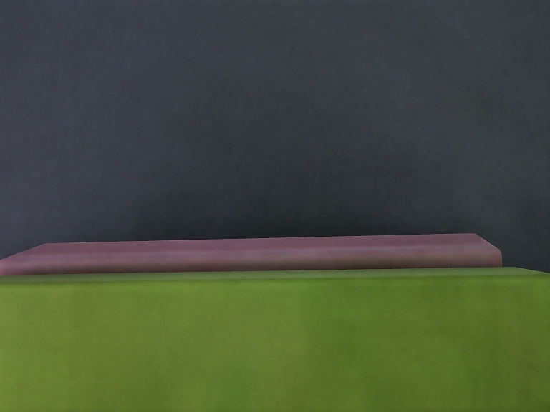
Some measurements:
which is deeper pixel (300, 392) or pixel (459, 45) pixel (459, 45)
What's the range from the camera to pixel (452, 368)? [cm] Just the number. 5.7
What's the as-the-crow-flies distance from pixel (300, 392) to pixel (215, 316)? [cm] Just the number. 1.1
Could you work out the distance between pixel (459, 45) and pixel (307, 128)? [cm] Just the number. 3.6
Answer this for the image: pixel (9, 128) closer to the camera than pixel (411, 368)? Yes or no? No.
